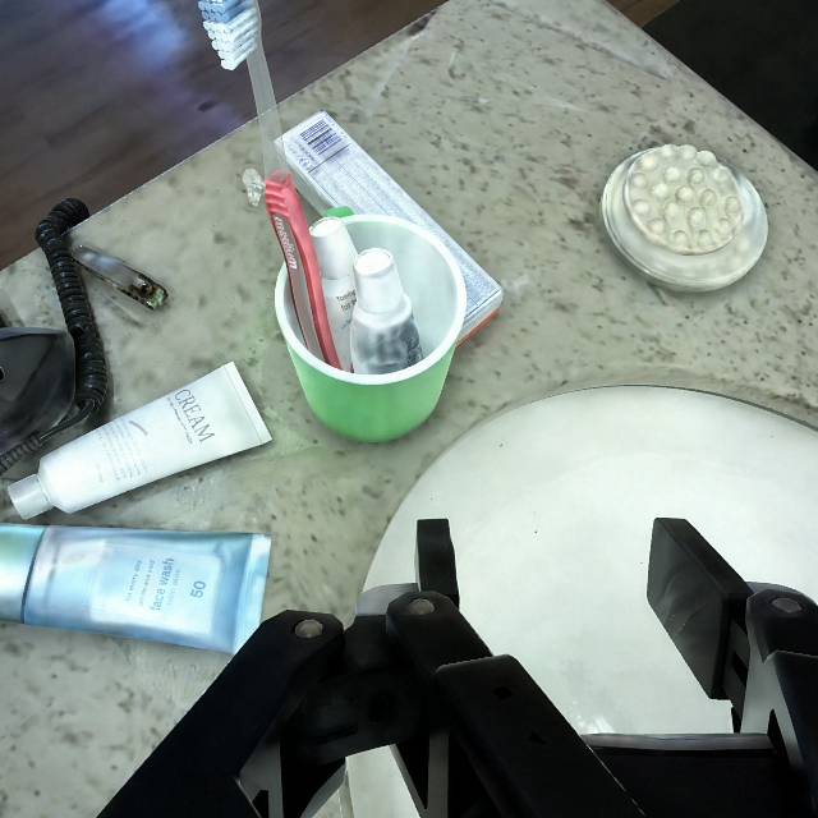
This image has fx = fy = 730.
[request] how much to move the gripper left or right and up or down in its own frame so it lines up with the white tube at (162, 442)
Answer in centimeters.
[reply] 14.2 cm left, then 2.4 cm down
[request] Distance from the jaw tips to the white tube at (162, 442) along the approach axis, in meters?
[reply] 0.162 m
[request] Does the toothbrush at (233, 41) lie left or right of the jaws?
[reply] left
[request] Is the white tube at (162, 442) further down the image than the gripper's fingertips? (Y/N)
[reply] N
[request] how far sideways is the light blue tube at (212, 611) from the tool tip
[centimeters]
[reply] 11.6 cm left
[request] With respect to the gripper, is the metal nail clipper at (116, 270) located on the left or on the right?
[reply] left
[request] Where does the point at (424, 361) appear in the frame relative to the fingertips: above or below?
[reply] above
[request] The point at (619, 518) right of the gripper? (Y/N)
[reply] Y
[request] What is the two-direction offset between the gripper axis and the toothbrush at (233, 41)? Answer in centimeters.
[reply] 8.2 cm left, then 12.5 cm up
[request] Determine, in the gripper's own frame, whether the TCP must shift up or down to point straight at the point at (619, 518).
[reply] down
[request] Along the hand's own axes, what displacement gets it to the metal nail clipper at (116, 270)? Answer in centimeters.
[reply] 17.8 cm left, then 4.9 cm up, then 22.5 cm forward
